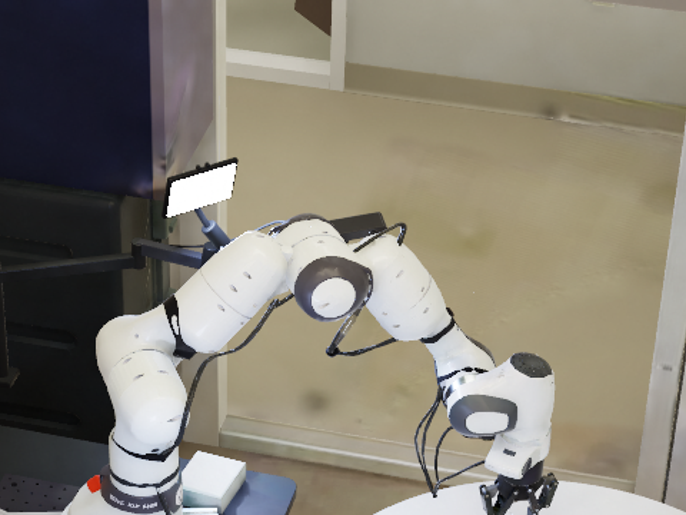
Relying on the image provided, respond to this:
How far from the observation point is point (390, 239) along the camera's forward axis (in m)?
3.222

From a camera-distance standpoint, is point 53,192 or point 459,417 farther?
point 53,192

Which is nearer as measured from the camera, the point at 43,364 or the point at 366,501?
the point at 43,364

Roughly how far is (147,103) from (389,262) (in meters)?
0.964

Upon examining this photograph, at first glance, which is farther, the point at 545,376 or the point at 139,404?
the point at 545,376

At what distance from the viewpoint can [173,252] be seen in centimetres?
374.8

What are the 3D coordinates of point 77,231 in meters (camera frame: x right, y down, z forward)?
(-0.534, -0.053, 4.175)

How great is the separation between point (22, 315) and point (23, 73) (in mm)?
566

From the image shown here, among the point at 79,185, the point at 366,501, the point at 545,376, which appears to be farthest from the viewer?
the point at 366,501

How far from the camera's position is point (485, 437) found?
351.5cm

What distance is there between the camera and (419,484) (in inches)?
191.42

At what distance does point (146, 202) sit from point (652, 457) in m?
1.289

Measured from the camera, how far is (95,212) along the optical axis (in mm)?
4141

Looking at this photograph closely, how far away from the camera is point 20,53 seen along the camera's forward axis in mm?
4002

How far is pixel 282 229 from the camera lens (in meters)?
3.241

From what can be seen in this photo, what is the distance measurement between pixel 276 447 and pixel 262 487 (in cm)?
129.1

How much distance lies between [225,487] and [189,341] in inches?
18.60

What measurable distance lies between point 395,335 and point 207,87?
1.189 metres

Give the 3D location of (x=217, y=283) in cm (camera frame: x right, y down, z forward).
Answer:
(-19.0, 4.0, 314.9)

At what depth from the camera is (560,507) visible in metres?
3.671

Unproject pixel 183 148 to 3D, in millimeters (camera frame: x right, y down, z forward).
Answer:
(-321, -221, 4184)

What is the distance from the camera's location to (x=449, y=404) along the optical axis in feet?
11.121

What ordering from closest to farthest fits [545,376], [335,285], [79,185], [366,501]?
[335,285], [545,376], [79,185], [366,501]
